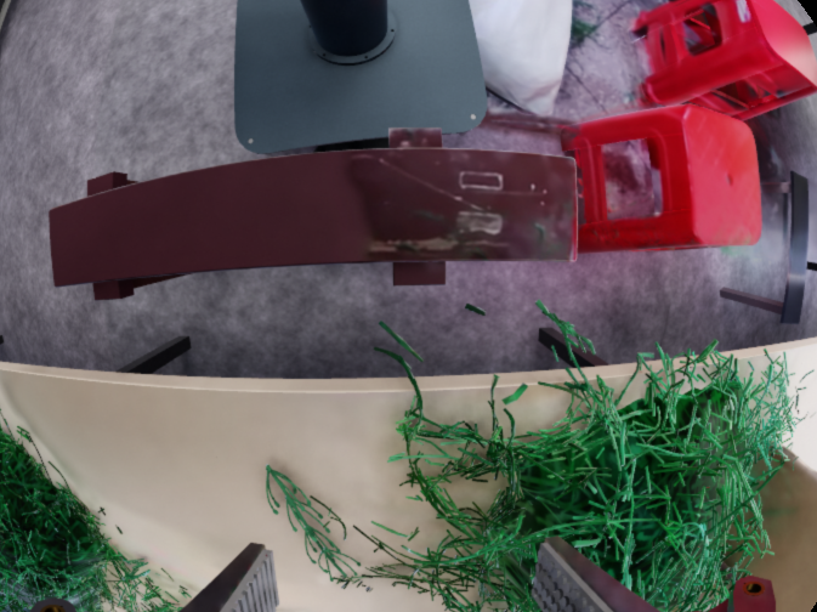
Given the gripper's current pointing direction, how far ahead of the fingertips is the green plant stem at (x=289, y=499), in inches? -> approx. 3.9 in
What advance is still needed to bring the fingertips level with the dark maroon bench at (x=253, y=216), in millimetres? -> approx. 292 mm
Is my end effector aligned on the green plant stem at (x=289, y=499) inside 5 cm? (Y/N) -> N
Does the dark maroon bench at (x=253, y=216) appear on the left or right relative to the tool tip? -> left
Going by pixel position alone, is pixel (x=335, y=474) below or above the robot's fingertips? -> above
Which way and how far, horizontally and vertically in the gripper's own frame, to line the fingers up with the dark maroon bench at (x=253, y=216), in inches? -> left: 6.9 in and up: 9.8 in
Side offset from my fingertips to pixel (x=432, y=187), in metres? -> right: 0.050 m
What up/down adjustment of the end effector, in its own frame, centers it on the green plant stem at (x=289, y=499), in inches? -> down: 0.7 in
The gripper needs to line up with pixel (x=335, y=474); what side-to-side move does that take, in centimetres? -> left: 3.8 cm
